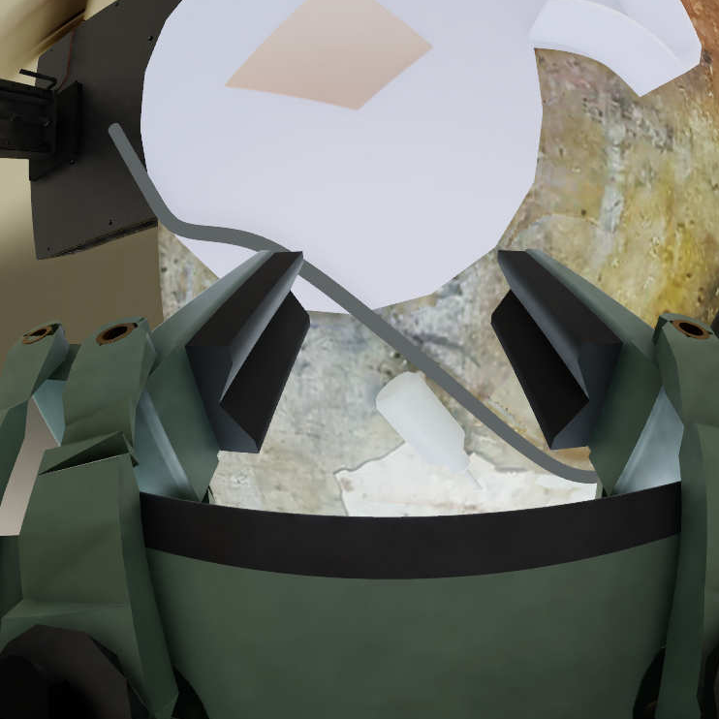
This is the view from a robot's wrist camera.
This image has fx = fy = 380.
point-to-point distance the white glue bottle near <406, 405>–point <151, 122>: 217 mm.
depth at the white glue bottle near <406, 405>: 175 mm.
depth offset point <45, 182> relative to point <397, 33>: 430 mm.
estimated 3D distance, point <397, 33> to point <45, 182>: 865 mm.
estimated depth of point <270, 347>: 79 mm.
